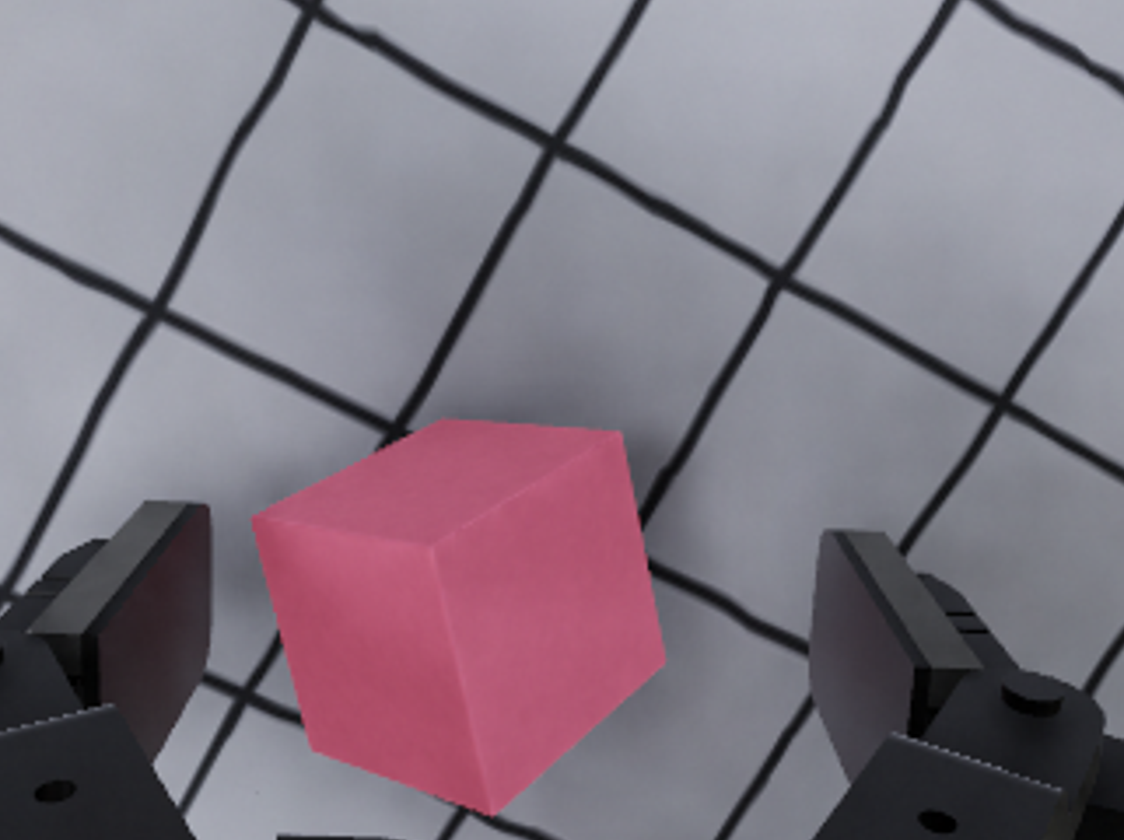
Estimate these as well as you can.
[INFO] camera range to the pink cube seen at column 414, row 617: 0.138 metres.
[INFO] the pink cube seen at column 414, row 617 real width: 0.047 metres.
